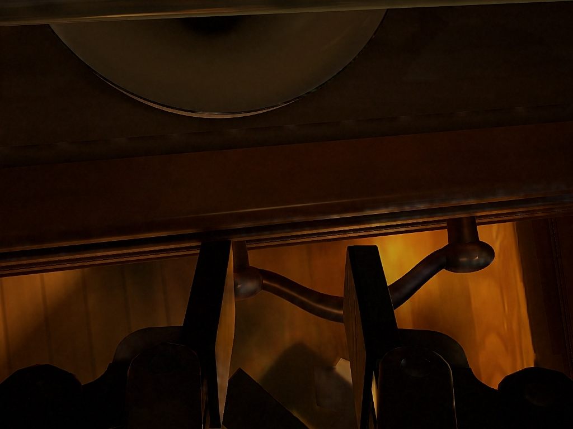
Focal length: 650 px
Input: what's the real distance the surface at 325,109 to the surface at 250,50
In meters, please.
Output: Approximately 0.038 metres
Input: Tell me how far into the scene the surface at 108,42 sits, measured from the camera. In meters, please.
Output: Approximately 0.233 metres
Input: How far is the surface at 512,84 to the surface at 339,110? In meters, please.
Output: Approximately 0.077 metres
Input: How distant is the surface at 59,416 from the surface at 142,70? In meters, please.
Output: Approximately 0.161 metres
